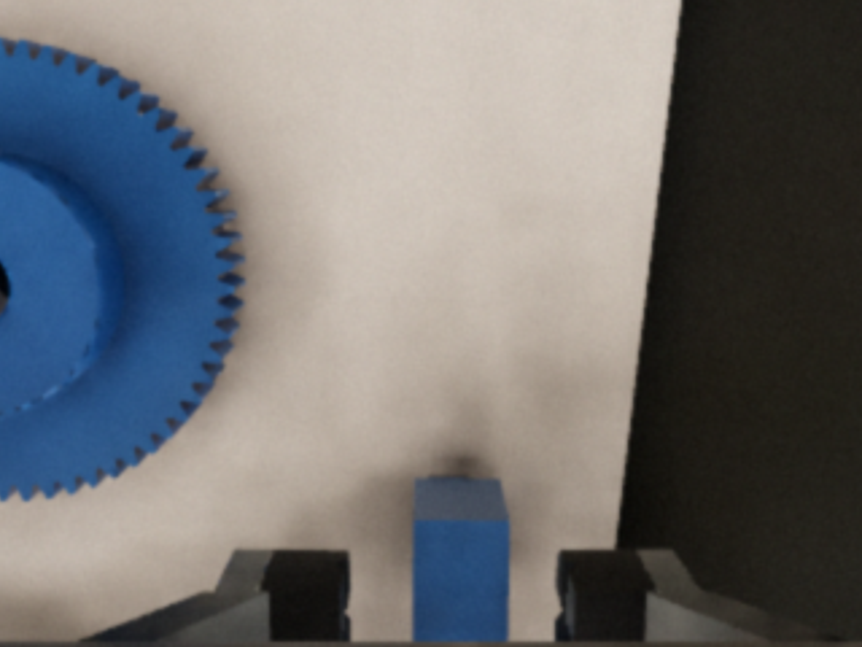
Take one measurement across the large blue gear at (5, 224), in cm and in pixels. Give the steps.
Actual size ≈ 6.2 cm
Edges: (5, 38), (5, 501)
Size in pixels = 501 - 38 = 463 px
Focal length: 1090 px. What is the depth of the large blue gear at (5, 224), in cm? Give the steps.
Distance from the camera = focal length · actual size / size in pixels = 1090 · 6.2 / 463 = 14.6 cm
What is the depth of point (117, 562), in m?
0.164
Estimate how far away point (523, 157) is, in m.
0.153
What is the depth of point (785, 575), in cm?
17.2
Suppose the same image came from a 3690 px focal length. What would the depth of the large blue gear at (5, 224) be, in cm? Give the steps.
Distance from the camera = focal length · actual size / size in pixels = 3690 · 6.2 / 463 = 49.4 cm
